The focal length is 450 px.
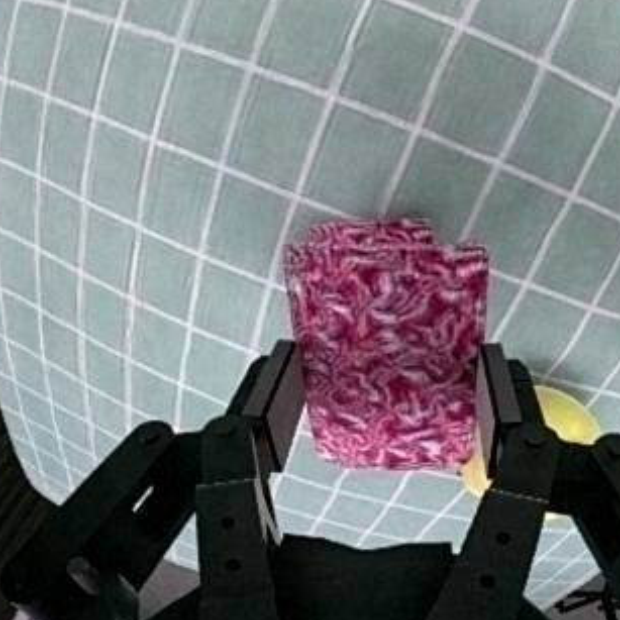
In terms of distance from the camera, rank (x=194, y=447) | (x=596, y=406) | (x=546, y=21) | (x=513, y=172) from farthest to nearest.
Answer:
(x=596, y=406), (x=513, y=172), (x=546, y=21), (x=194, y=447)

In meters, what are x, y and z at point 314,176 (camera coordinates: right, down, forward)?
(0.001, -0.057, 0.188)

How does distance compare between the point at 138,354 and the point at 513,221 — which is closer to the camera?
the point at 513,221

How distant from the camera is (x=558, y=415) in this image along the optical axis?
0.178 m

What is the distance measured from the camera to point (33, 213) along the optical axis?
0.235m

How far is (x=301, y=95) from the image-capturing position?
17.1cm

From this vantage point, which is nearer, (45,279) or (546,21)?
(546,21)

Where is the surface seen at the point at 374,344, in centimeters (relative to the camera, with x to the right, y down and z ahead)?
(1.8, 1.0, 12.8)

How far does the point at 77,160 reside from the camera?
21.0 centimetres

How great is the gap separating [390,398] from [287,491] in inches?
8.09

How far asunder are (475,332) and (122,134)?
18.2 centimetres

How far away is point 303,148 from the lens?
0.182m

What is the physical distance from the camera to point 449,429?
0.458 feet

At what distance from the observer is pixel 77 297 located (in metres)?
0.259

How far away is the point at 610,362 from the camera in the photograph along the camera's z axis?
0.203m

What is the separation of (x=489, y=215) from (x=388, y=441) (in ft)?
0.347
